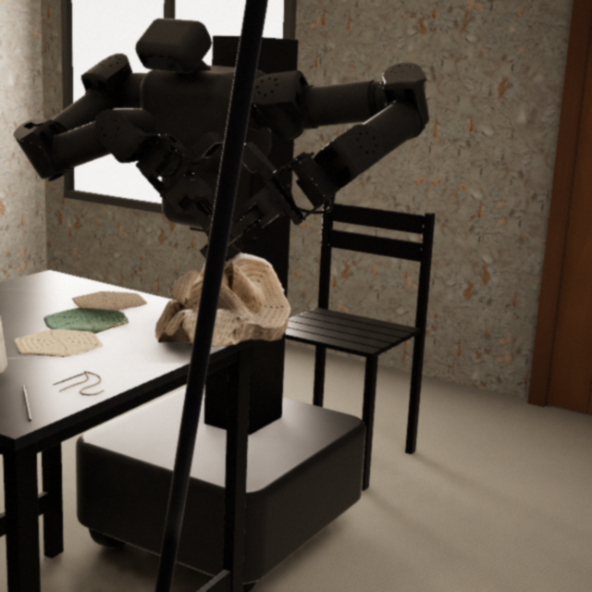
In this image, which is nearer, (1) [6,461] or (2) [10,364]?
(1) [6,461]

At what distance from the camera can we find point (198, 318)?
4.166 ft

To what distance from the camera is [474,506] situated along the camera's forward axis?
2.816 m

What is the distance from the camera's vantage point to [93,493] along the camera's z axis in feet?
7.815

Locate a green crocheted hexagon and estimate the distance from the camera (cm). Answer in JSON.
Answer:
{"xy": [90, 315], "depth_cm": 194.6}

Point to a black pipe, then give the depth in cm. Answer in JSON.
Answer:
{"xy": [231, 169], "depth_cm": 116.6}

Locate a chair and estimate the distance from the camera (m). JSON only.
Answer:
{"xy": [363, 340], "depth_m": 2.887}

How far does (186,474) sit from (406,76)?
894mm

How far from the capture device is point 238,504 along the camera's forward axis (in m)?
2.027

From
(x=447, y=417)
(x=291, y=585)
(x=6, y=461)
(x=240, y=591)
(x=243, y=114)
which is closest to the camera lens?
(x=243, y=114)

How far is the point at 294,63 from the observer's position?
2.366m

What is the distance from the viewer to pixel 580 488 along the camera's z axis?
2.966 metres

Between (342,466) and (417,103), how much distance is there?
1.092 meters

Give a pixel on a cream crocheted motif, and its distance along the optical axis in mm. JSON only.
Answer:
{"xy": [63, 338], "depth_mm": 1792}

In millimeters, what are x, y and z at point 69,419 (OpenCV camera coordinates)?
(-346, 189, 1436)

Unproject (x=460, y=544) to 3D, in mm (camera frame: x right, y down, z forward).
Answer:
(454, 686, 2591)

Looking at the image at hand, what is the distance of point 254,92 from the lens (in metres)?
1.998

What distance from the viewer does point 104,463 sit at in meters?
2.341

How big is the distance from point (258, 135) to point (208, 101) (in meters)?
0.166

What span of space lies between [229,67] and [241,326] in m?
0.772

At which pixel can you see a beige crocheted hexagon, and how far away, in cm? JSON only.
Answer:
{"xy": [108, 302], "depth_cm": 205.1}

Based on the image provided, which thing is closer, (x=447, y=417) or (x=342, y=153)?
(x=342, y=153)
